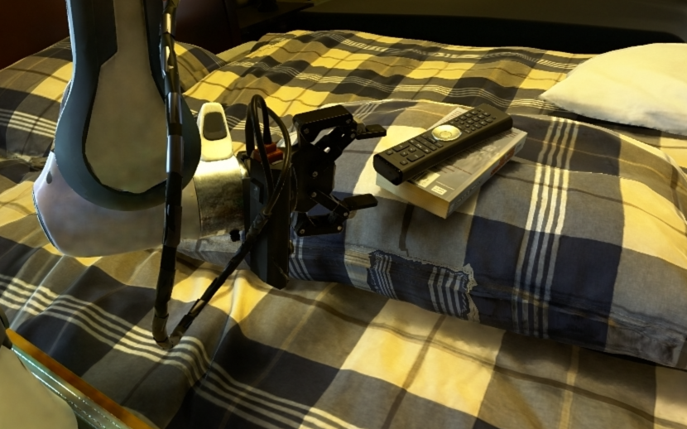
When you look at this photo, can you tell me which of the two, the black remote control @ <425, 145> or the surface at <643, 156>, is positioned farther away from the camera that took it?
surface at <643, 156>

How far does the camera sit from the surface at <495, 355>, in mm?
591

How far apart, point to point, are the surface at <16, 414> and the black remote control @ <425, 145>, in mm?
462

Along the viewing direction, how far away is the surface at <585, 268>, in mm?
547

Assess if the surface at <383, 198> is at a larger distance from the camera than the surface at <16, 414>. Reply YES or NO.
YES

